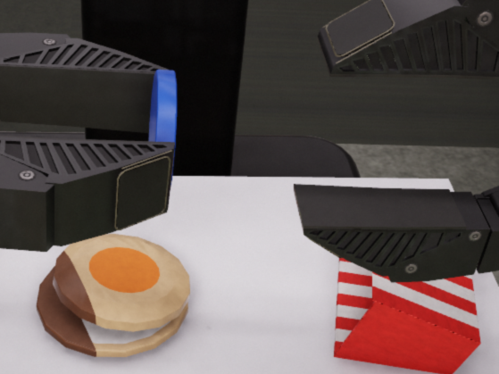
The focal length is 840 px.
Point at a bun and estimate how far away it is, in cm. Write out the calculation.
Pixel: (95, 287)
Edge pixels: (37, 295), (189, 295)
Size in the image = 189 - 37 = 152 px
Actual size ≈ 8.7 cm
Distance from the camera = focal length · actual size / size in the image = 840 · 8.7 / 152 = 48.1 cm
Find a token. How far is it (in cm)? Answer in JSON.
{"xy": [164, 96], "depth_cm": 28.8}
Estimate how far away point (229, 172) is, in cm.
86.6
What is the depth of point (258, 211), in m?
0.566
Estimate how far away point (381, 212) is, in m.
0.327
